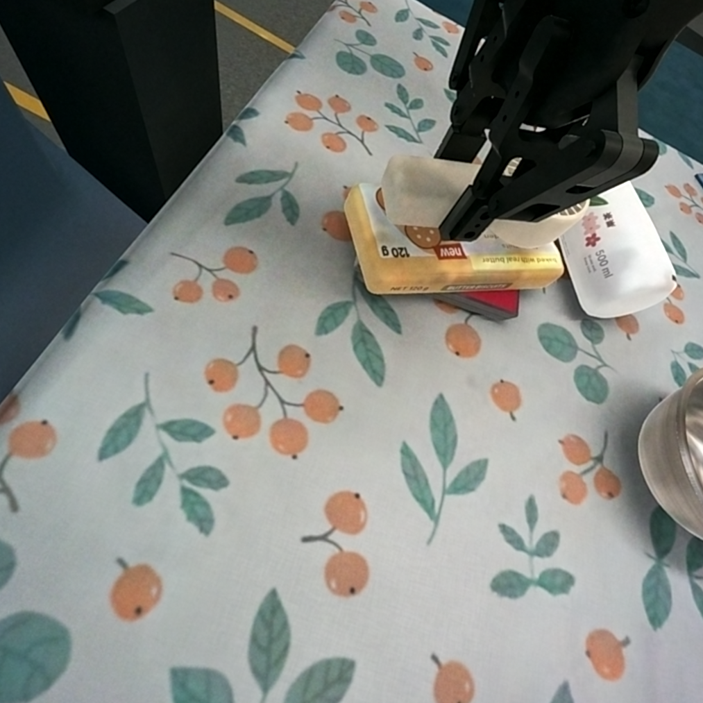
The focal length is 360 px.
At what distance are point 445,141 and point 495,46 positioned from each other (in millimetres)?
53

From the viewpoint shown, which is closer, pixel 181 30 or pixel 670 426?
pixel 670 426

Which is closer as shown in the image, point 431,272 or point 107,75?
point 431,272

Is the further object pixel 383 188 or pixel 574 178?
pixel 383 188

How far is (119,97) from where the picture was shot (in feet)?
1.183

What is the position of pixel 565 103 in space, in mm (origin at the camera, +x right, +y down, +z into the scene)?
(80, -93, 136)

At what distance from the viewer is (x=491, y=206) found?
17.0cm

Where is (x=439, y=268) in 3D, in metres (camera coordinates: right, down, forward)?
(0.056, -0.054, 0.232)

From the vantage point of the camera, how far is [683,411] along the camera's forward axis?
0.224 metres

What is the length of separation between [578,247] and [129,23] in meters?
0.414

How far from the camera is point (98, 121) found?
401 mm

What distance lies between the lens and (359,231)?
0.785 feet

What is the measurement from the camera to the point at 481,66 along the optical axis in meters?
0.168

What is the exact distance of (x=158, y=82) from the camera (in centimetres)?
36.7

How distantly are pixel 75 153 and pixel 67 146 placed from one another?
0.010 metres

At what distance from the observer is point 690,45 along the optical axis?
129.8cm

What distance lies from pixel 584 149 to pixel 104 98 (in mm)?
452
